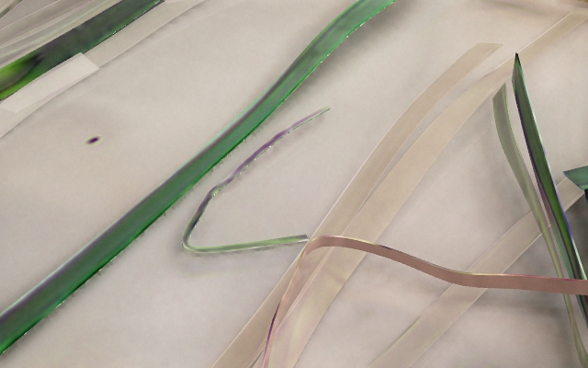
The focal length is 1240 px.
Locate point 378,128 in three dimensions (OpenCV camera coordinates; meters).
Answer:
(0.028, -0.018, 0.407)

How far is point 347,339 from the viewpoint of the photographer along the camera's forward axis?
0.333 m

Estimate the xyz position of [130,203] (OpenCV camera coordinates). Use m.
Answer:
(-0.050, 0.006, 0.377)

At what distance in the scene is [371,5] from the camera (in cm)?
44.5

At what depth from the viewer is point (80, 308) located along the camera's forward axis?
34.2cm

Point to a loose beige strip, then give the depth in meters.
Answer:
(368, 218), 0.364 meters

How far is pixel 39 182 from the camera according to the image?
1.262 ft

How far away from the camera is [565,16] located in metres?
0.462

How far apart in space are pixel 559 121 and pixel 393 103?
0.055 m

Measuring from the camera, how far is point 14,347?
33.0cm

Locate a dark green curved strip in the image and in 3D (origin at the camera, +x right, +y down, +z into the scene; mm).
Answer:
(559, 227), at (76, 12, 355)

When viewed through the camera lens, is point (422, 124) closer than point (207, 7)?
Yes

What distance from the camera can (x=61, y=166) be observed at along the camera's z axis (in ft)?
1.282

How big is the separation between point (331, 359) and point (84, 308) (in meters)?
0.070

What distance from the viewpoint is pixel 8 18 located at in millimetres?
459

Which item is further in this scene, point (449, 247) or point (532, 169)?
point (532, 169)

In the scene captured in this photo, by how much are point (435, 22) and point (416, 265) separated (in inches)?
5.72

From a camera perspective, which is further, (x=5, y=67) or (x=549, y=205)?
(x=5, y=67)

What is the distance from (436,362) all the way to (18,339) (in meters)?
0.111
